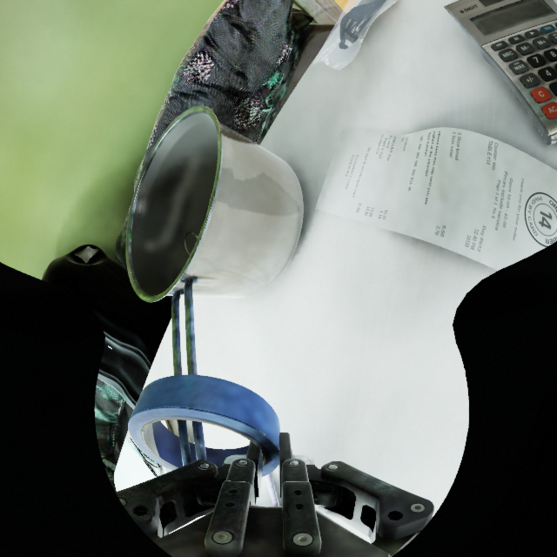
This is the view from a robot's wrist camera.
How far from the tips of my gripper is the steel pot at (232, 265) (centimetres)? Answer: 12.9 centimeters
